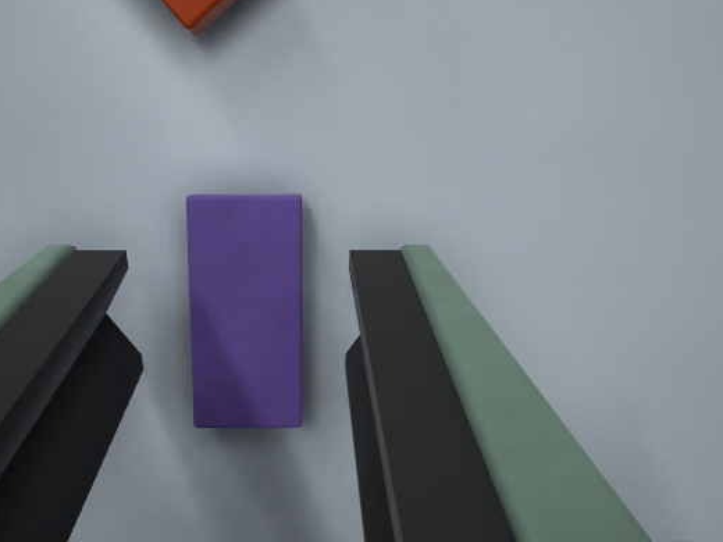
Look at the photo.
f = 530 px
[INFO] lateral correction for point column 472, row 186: right
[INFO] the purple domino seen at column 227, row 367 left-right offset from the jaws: left 0.005 m
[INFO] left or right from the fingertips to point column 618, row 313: right
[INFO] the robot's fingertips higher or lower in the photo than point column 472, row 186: lower
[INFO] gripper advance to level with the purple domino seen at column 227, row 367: 0.011 m
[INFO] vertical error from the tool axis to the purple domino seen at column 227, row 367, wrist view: down 0.018 m
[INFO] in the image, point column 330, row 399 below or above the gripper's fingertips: below
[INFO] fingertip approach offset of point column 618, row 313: 0.020 m
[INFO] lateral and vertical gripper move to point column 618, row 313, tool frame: right 0.072 m, down 0.012 m
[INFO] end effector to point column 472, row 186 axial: 0.026 m
